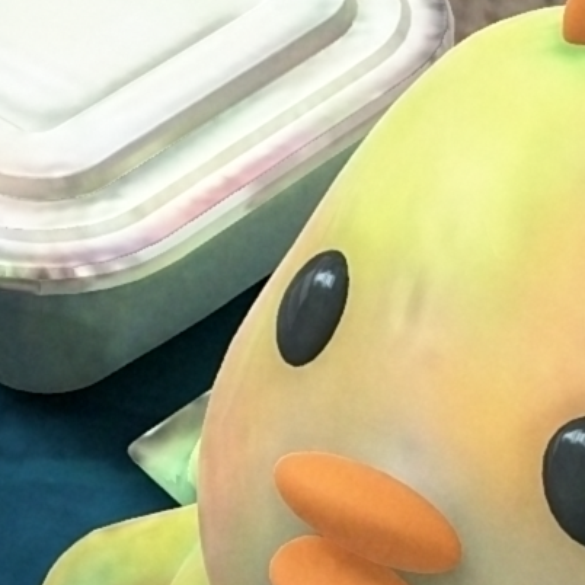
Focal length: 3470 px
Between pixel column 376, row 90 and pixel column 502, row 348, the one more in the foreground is pixel column 502, row 348.
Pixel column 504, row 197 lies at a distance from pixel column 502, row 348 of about 19 mm.
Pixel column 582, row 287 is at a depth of 420 mm.
